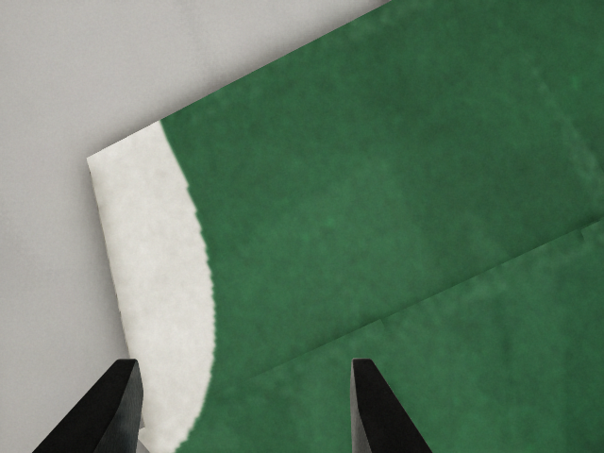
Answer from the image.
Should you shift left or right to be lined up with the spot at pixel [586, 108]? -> Right
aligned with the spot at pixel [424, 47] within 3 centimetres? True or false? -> False
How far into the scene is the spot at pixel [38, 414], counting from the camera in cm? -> 21.0 centimetres
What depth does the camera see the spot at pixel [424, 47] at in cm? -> 17.9 centimetres
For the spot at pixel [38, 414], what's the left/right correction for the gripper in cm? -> 6.8 centimetres left
